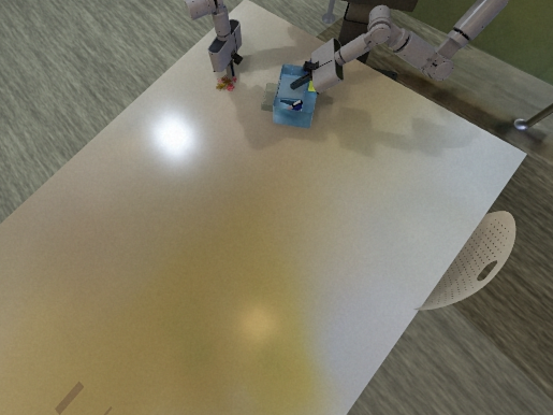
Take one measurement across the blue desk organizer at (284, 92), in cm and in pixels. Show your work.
Physical size ≈ 22.2 cm
Edge pixels: (284, 124), (295, 65)
Size in the image = √((295 − 284)² + (124 − 65)²) = 60 px
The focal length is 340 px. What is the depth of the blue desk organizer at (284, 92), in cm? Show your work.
Depth = focal length × physical size ÷ size in the image = 340 × 22.2 ÷ 60 = 125.8 cm
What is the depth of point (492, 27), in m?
1.78
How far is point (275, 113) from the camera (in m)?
1.22
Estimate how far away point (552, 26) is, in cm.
160.1
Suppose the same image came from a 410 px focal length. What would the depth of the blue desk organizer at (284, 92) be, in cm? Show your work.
Depth = focal length × physical size ÷ size in the image = 410 × 22.2 ÷ 60 = 151.7 cm
